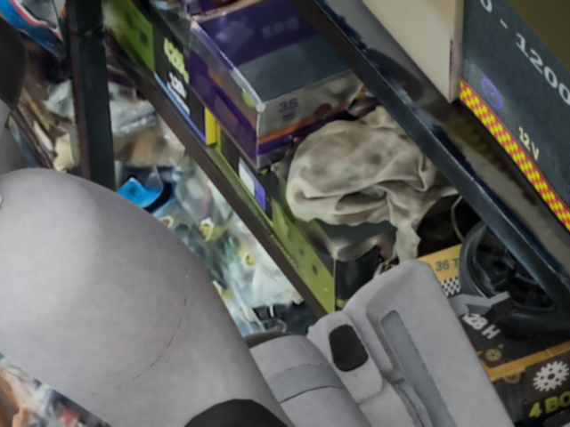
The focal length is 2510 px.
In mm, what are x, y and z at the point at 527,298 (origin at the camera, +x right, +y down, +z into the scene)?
(182, 64, 1886)

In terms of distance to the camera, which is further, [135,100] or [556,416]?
[135,100]

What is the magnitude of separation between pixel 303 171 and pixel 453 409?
0.341m

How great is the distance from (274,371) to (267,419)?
0.164m

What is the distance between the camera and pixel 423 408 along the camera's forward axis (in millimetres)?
1691

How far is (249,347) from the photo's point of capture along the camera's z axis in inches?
62.40

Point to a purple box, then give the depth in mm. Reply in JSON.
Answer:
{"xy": [282, 141], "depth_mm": 2015}

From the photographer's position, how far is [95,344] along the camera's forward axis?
4.320 feet

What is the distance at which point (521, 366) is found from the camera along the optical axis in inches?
74.16

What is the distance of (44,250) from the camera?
128.1cm

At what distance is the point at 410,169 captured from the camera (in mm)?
1988

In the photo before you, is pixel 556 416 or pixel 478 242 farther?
pixel 478 242

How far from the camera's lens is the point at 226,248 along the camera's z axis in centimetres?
242.1

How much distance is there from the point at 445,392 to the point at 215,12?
0.501 meters

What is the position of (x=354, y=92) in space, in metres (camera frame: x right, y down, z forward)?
(0.056, -0.098, 2.030)

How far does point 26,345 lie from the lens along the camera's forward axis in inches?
51.47

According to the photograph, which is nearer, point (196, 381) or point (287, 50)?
point (196, 381)

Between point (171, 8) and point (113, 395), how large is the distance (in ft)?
2.739
